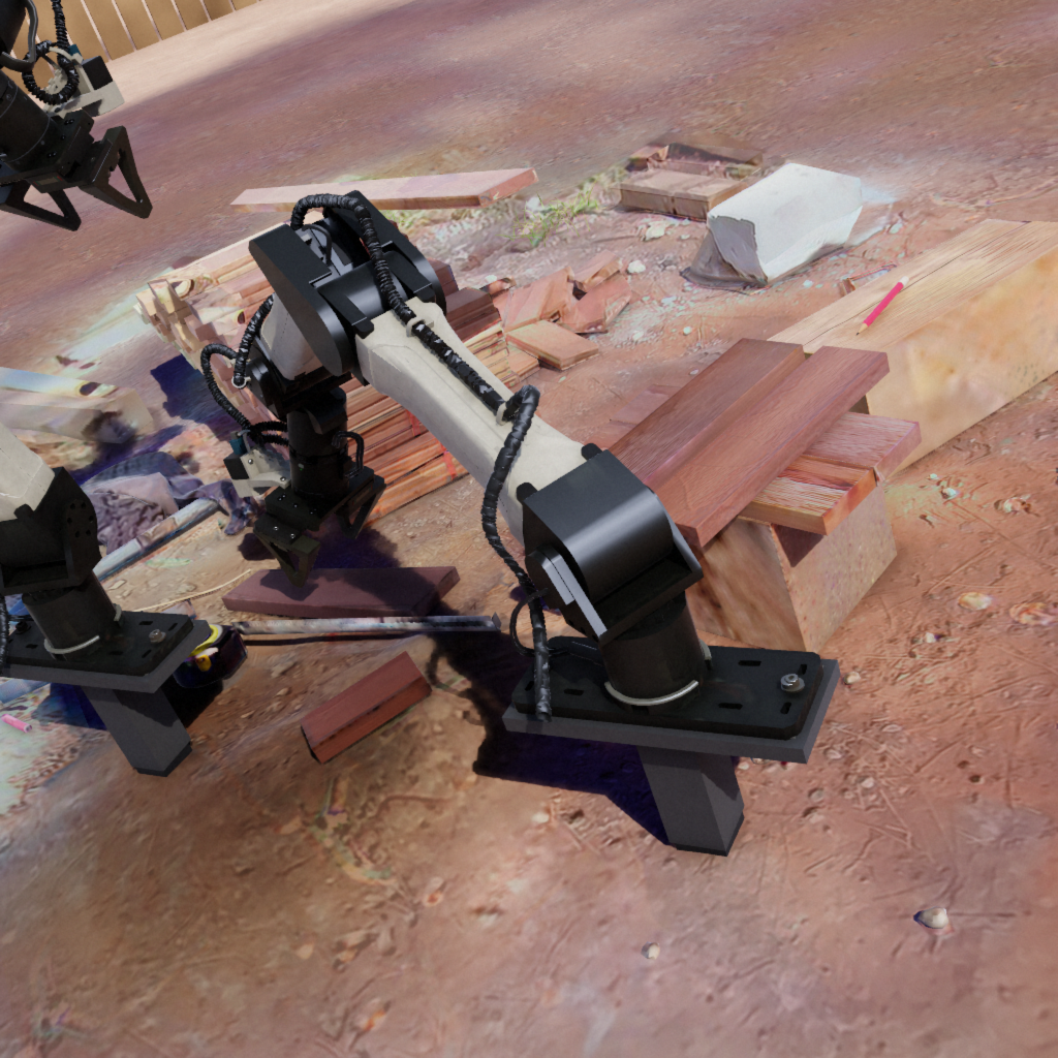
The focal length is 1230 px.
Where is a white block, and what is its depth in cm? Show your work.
Pixel: (777, 222)
Opposite edges: (753, 185), (797, 268)
Size in pixels = sqrt((797 - 753)^2 + (268 - 185)^2) = 94 px
Physical size: about 13.5 cm
Depth = focal length * physical size / size in pixels = 1230 * 13.5 / 94 = 176.6 cm
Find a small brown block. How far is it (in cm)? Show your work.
Pixel: (383, 693)
Opposite edges: (308, 742), (420, 670)
Size in pixels = sqrt((420 - 308)^2 + (742 - 670)^2) = 133 px
Physical size: about 11.3 cm
Depth = focal length * physical size / size in pixels = 1230 * 11.3 / 133 = 104.5 cm
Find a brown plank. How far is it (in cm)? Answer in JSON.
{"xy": [702, 506], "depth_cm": 89.7}
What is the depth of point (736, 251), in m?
1.658
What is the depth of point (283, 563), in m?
1.244
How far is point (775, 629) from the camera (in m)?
0.993
